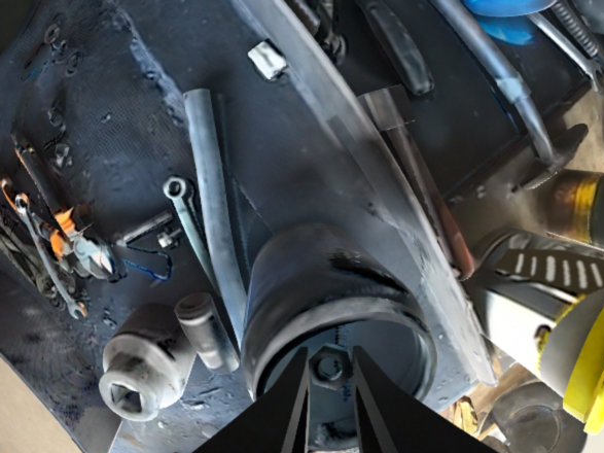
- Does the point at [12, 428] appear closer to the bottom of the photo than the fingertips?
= yes
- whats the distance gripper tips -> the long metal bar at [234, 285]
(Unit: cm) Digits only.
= 10.1
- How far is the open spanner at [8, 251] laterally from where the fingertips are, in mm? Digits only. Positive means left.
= 281
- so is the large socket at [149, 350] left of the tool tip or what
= yes
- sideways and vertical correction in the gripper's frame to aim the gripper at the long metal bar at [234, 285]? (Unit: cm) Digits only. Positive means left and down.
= (6.1, 1.3)
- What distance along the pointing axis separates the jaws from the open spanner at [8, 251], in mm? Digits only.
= 58
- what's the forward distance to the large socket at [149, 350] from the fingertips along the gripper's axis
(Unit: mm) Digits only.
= 36
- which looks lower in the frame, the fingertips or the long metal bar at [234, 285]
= the fingertips
